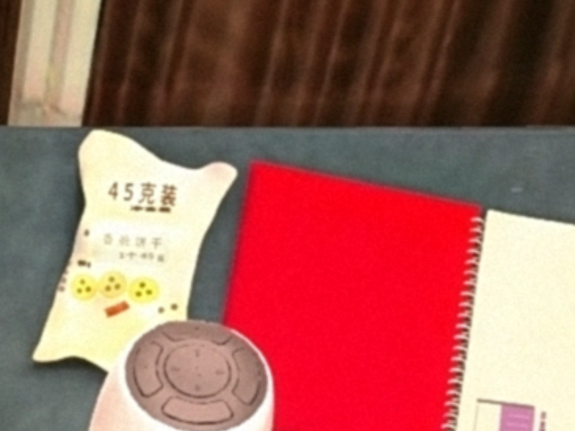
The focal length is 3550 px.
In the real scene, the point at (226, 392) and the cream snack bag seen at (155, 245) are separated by 0.76 metres, point to point.
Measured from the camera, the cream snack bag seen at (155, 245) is 2.43 metres away.
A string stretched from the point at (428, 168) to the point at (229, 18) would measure 0.19 metres.
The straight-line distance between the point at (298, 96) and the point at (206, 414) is 0.93 metres.
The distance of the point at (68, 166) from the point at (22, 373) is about 0.17 metres.
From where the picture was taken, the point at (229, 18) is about 2.48 metres away.
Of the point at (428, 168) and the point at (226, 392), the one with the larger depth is the point at (428, 168).
